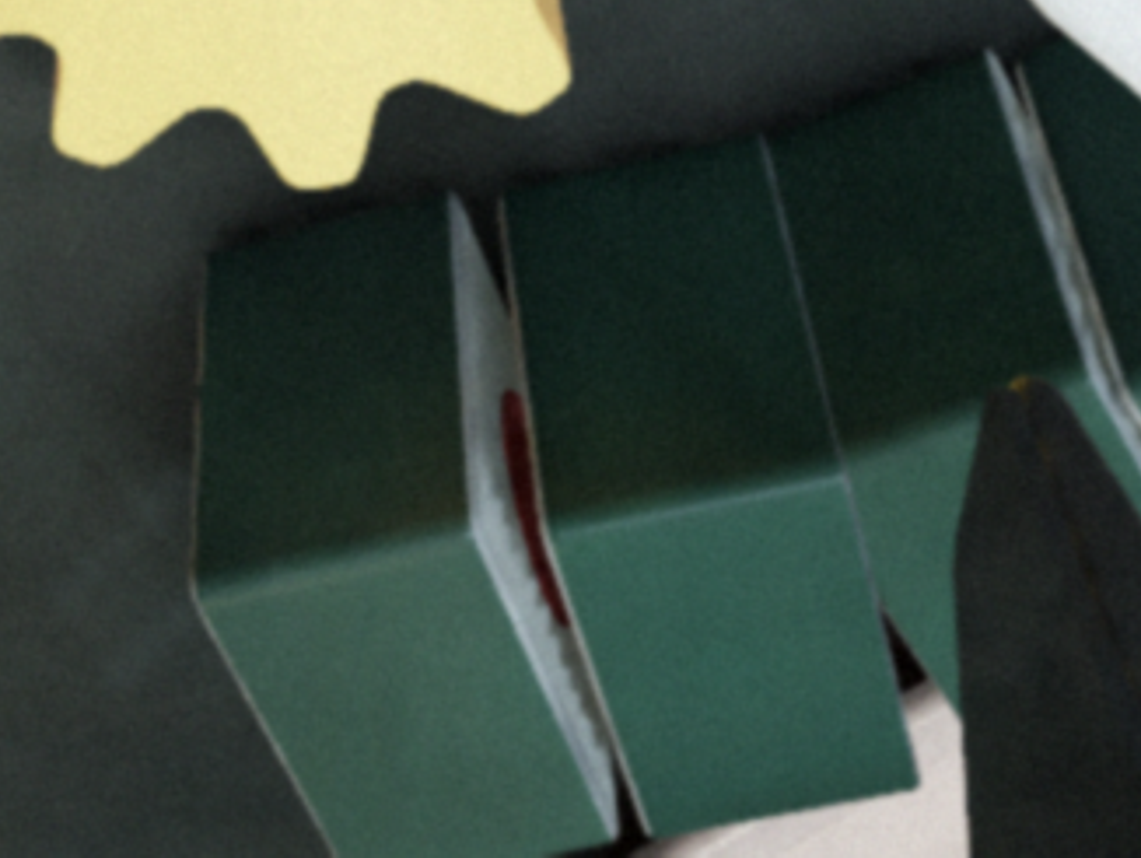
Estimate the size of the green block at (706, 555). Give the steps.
Actual size ≈ 5.0 cm
Edges: (612, 164), (769, 815)
Size in the image = √((769 − 612)² + (815 − 164)²) = 670 px
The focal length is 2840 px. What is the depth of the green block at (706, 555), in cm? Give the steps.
Depth = focal length × actual size ÷ size in the image = 2840 × 5.0 ÷ 670 = 21.2 cm
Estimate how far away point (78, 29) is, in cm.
18.9
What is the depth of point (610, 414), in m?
0.200
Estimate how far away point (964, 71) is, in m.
0.211
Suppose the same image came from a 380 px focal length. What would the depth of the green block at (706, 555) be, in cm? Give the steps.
Depth = focal length × actual size ÷ size in the image = 380 × 5.0 ÷ 670 = 2.8 cm
